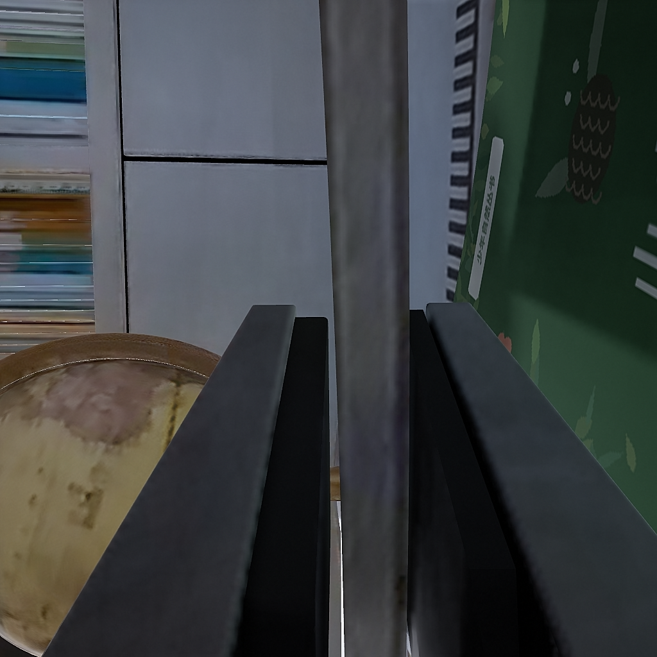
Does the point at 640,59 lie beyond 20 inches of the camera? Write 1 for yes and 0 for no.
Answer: 0
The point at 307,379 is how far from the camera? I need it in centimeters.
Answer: 5.5 centimeters.
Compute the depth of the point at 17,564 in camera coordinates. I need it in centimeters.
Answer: 37.6 centimeters.
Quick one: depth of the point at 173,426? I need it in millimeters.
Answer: 401 millimeters.
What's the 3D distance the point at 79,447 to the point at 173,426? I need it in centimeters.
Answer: 4.8 centimeters.
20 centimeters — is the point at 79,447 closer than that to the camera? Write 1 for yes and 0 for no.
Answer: 0
